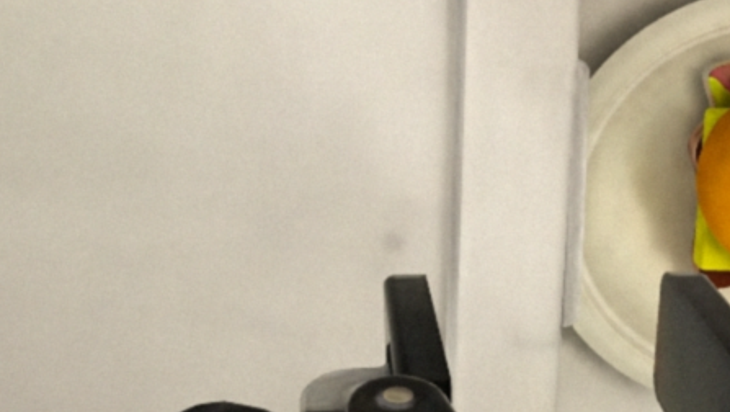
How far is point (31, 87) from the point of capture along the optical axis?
214 mm

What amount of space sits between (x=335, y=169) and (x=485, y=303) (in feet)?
0.142

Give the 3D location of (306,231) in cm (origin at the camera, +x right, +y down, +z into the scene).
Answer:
(-1.3, 0.5, 22.7)

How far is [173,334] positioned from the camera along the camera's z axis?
23.3 cm

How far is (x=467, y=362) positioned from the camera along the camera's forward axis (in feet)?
0.762

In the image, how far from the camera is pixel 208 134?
0.219 metres

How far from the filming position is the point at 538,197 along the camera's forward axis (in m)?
0.223

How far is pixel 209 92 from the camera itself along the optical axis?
8.51 inches

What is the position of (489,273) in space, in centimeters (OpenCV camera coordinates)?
(2.6, 1.4, 22.6)

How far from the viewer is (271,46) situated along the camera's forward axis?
21.3cm

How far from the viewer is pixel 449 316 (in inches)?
9.18

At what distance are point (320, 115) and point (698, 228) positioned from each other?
0.196 meters

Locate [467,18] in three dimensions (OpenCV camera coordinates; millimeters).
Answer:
(21, -37, 208)

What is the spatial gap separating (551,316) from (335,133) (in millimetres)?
62

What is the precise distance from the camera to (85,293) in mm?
230
